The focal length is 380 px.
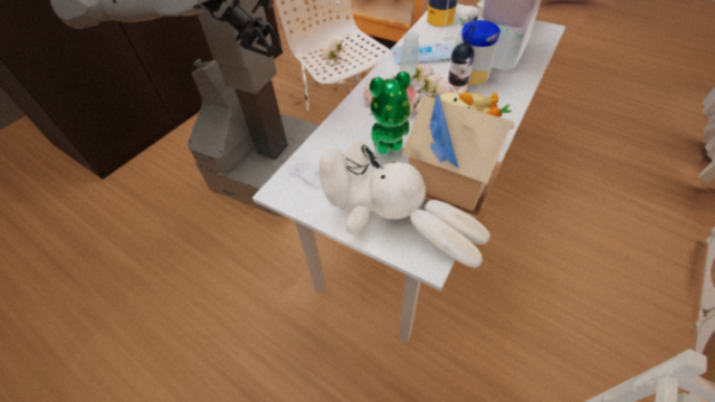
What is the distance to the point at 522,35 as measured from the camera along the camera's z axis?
4.482 ft

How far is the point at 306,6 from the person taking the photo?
2088 mm

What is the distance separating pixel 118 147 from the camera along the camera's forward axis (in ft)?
7.073

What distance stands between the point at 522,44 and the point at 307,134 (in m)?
1.056

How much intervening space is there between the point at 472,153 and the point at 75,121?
1.969 meters

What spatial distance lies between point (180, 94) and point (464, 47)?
1791 millimetres

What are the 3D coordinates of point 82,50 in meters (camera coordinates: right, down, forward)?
(-1.299, -0.709, 1.803)

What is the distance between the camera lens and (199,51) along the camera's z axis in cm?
231.9

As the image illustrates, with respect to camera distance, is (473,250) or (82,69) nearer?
(473,250)

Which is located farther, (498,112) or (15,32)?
(15,32)

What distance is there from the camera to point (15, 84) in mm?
1773

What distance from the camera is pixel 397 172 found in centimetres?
96.8

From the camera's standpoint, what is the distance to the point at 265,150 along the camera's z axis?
1.845m

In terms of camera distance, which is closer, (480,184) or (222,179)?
(480,184)

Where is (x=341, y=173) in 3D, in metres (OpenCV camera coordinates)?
(-0.041, -0.070, 0.972)

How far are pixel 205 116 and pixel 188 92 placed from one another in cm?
73.1

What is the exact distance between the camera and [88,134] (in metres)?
1.990
